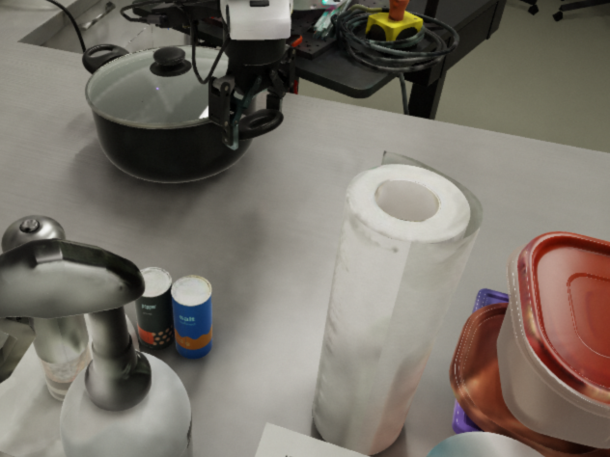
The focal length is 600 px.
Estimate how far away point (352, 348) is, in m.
0.475
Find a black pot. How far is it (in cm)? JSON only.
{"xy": [125, 150], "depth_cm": 81.7}
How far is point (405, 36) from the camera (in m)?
1.125
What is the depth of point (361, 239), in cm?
41.0
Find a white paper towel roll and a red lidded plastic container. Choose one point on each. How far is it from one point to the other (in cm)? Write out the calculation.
White paper towel roll: pixel (376, 298), depth ≈ 42.9 cm
Red lidded plastic container: pixel (555, 410), depth ≈ 43.8 cm
Gap across the image ≈ 15.6 cm
Depth gap = 43.8 - 42.9 = 0.9 cm
Distance = sqrt(gap across the image^2 + depth gap^2) = sqrt(15.6^2 + 0.9^2) = 15.6 cm
